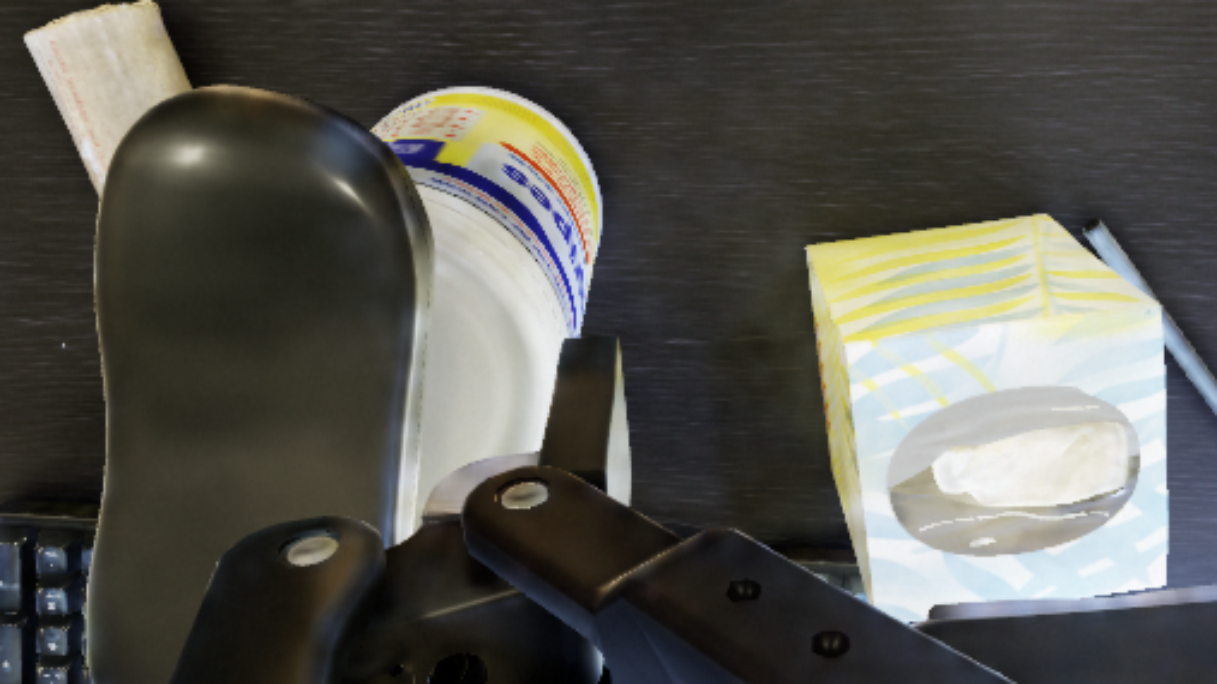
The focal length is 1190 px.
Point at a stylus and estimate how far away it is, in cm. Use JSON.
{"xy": [1213, 390], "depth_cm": 55.3}
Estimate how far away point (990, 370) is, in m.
0.41
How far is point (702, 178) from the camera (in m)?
0.52
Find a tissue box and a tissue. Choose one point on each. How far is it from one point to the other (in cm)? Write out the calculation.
Tissue box: at (999, 368), depth ≈ 41.3 cm
Tissue: at (990, 481), depth ≈ 42.7 cm
Difference in the image plane ≈ 4.2 cm
Depth difference = 42.7 − 41.3 = 1.4 cm
Total distance = √(difference in the image plane² + depth difference²) = √(4.2² + 1.4²) = 4.4 cm
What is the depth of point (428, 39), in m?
0.50
